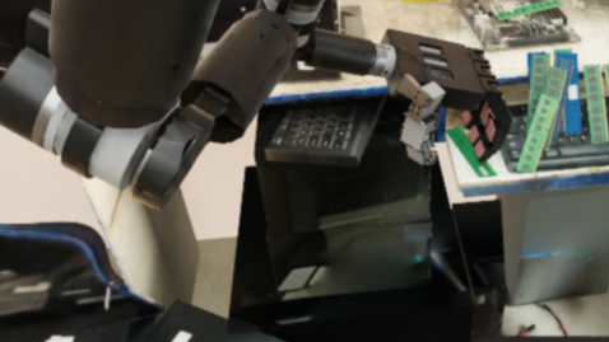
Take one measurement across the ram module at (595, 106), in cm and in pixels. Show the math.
Real size ~ 13.1 cm
Opposite edges: (591, 65), (600, 143)
Apparent size = sqrt((600 - 591)**2 + (143 - 65)**2) = 79 px
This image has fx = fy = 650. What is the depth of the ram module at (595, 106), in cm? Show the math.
Distance from the camera = focal length * real size / apparent size = 650 * 13.1 / 79 = 107.8 cm
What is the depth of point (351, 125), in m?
1.119
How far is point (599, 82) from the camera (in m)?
1.082
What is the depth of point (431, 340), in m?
1.363
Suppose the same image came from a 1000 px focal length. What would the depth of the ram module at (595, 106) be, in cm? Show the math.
Distance from the camera = focal length * real size / apparent size = 1000 * 13.1 / 79 = 165.8 cm
